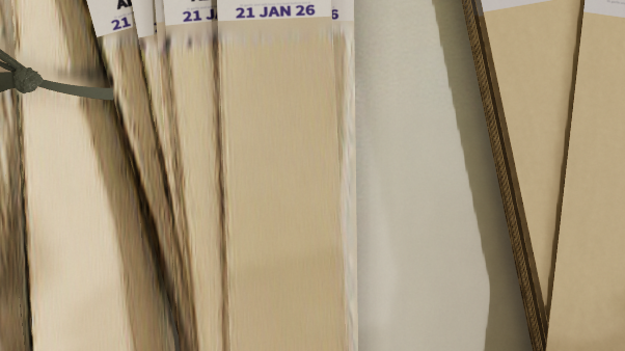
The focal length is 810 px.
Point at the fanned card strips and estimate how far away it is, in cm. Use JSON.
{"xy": [299, 198], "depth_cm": 32.0}
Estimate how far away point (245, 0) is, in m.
0.324
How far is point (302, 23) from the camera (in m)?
0.324
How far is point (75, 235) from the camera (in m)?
0.327
